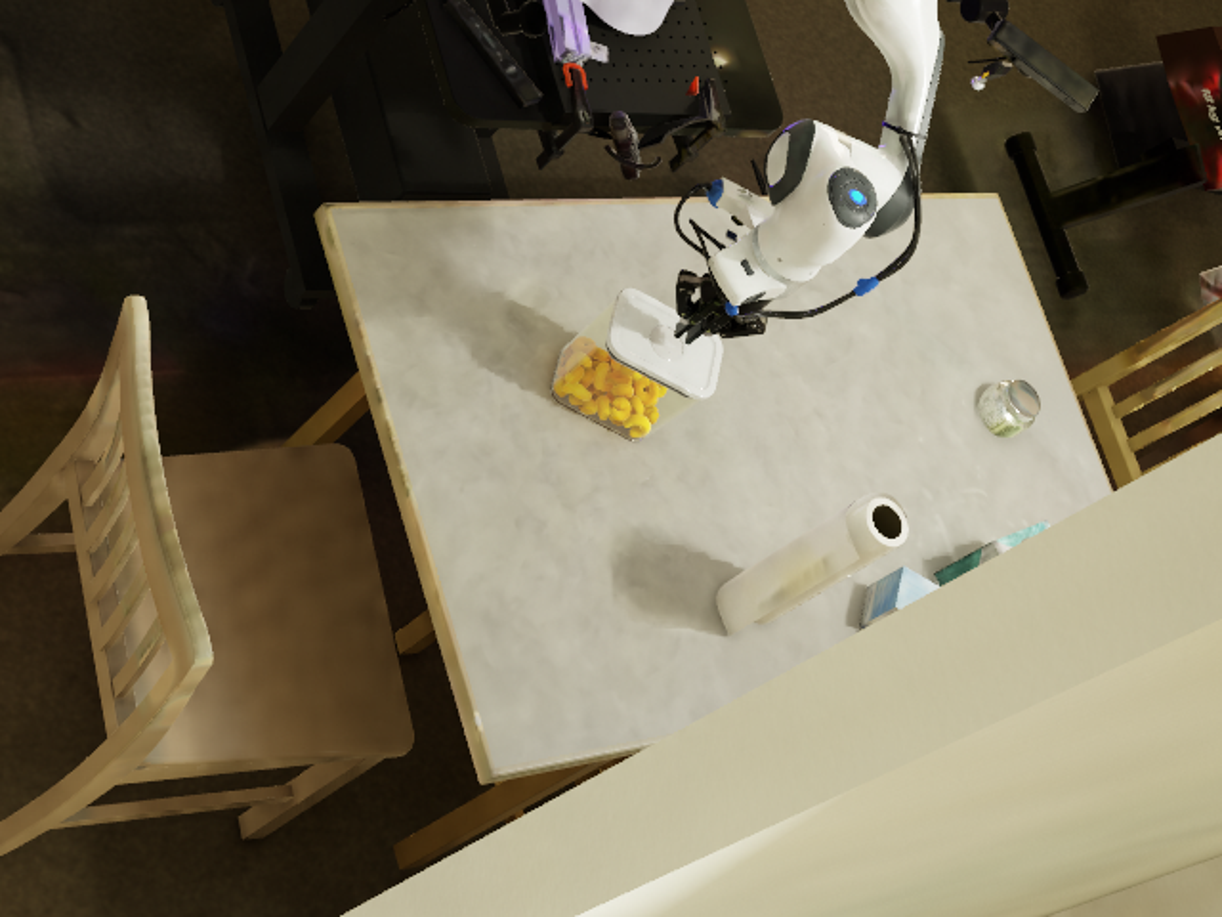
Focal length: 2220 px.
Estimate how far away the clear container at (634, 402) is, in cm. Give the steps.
True size ≈ 16.0 cm
Opposite edges: (574, 338), (656, 431)
Apparent size = √((656 - 574)² + (431 - 338)²) = 124 px
Distance = focal length × true size / apparent size = 2220 × 16.0 / 124 = 286.5 cm
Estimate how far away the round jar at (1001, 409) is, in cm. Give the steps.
True size ≈ 8.1 cm
Opposite edges: (988, 387), (1017, 435)
Apparent size = √((1017 - 988)² + (435 - 387)²) = 56 px
Distance = focal length × true size / apparent size = 2220 × 8.1 / 56 = 321.1 cm
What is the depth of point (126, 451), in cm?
243.7
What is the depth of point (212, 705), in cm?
277.6
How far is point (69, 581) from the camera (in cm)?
323.5
